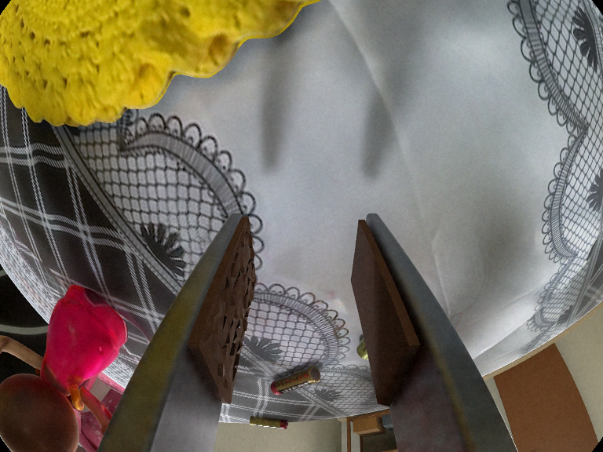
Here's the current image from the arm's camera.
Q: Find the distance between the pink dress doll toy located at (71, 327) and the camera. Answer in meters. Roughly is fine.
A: 0.13
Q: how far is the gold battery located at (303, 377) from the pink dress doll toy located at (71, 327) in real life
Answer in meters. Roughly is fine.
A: 0.19
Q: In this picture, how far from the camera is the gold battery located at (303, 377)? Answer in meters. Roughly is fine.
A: 0.17
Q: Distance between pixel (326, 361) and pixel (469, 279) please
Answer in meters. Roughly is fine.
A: 0.12
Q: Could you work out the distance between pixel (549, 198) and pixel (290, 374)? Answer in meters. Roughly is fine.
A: 0.22
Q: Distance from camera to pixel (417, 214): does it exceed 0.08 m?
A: Yes
